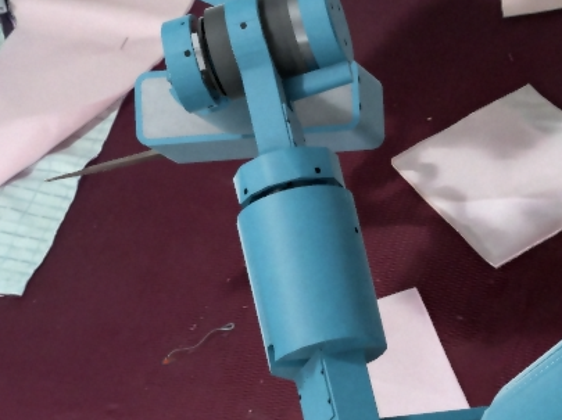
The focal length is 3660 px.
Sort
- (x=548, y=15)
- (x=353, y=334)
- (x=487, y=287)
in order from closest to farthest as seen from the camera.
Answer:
(x=353, y=334) < (x=487, y=287) < (x=548, y=15)

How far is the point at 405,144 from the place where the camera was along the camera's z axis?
2.572m

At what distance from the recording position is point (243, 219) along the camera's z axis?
2.076 m

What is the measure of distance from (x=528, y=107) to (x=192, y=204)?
24.6cm

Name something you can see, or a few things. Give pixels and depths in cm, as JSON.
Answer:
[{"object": "pinkish white fabric square", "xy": [529, 180], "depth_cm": 252.1}]

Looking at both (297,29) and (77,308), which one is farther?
(77,308)

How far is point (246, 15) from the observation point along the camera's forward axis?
6.893ft

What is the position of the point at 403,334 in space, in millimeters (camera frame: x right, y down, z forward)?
(82, 84, 2451)

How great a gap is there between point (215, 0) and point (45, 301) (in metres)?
0.243

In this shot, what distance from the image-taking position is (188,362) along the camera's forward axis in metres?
2.474

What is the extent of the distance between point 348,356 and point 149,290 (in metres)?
0.504

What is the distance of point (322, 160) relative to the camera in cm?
207.8

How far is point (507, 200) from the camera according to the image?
251.1 cm

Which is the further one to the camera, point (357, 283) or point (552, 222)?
point (552, 222)

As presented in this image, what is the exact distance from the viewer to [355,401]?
6.659 ft

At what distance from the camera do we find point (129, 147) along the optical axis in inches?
103.29

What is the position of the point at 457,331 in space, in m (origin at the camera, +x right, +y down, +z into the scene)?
(0.118, 0.082, 2.445)

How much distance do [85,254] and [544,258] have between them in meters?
0.327
